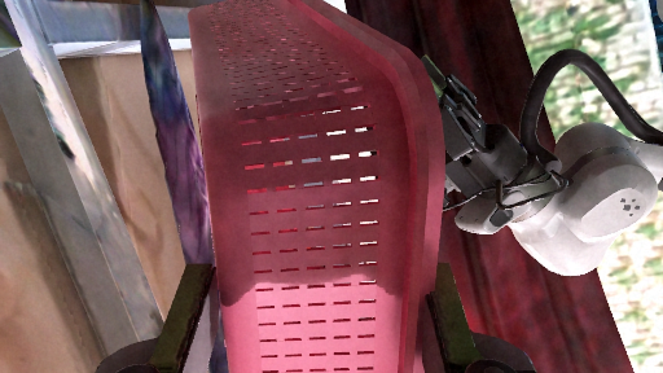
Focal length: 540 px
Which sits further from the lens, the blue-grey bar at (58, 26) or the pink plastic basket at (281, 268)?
The blue-grey bar is further away.
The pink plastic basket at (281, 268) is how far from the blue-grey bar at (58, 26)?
~555 millimeters
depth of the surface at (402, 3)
I'd estimate 1015 millimeters.
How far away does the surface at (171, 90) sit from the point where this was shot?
Estimated at 677 millimeters.
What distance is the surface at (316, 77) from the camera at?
Maybe 145 millimeters.
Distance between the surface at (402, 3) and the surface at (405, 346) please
They're about 957 millimeters apart.
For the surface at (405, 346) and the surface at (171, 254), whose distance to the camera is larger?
The surface at (171, 254) is farther.
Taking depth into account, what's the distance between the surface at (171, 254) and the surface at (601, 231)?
Close to 554 millimeters.
